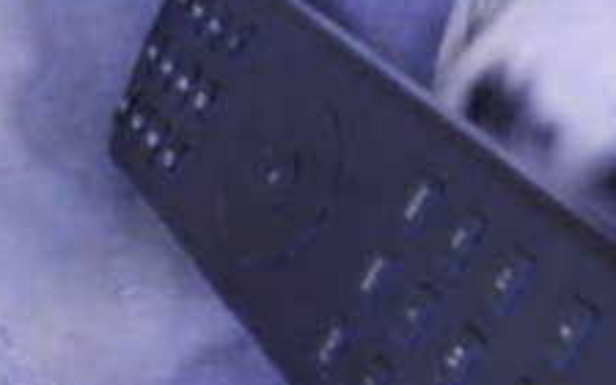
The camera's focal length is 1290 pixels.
Calculate the distance from the black remote seen at 259,152 to pixel 537,160. [cm] Reply in plain English.
The distance of the black remote seen at 259,152 from pixel 537,160 is about 5.2 cm.
Can you tell me whether pixel 193,4 or the black remote seen at 259,152 is closer to the camera? Reply in plain English.
Depth-wise, of pixel 193,4 and the black remote seen at 259,152, the nearer is the black remote seen at 259,152.
how far between pixel 237,301 and pixel 578,9
[cm] Reply in plain English.
Measured point to point, pixel 237,301 and pixel 578,9 are 7.6 cm apart.
